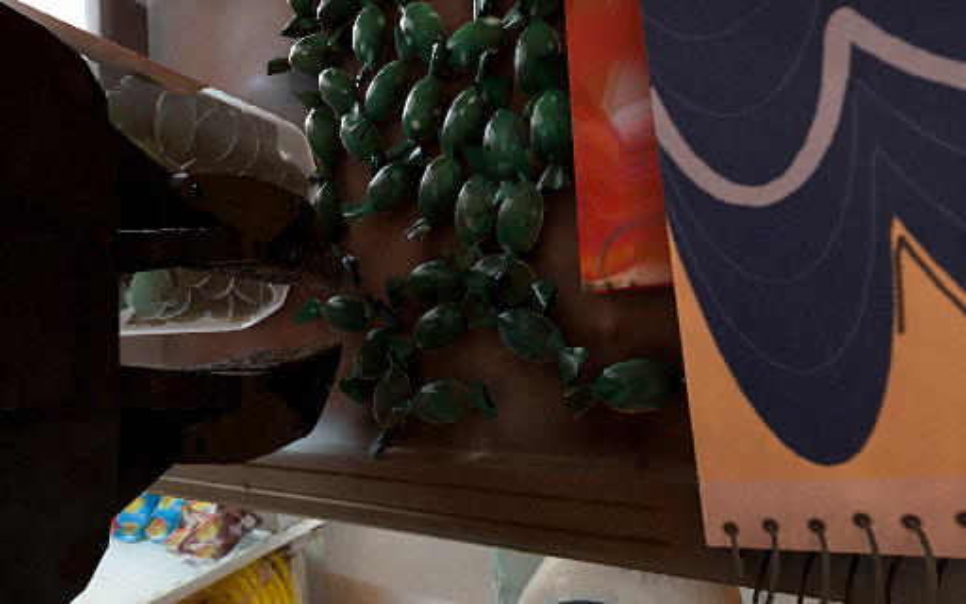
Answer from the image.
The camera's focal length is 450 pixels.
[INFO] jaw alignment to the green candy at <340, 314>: right: 0.2 centimetres, then up: 0.0 centimetres
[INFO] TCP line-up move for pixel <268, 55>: left: 5.6 centimetres, then up: 14.3 centimetres
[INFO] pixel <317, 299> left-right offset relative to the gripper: left: 2.0 centimetres
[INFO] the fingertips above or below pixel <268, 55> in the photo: below
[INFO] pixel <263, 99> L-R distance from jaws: left: 6.1 centimetres
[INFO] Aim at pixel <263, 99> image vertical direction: up
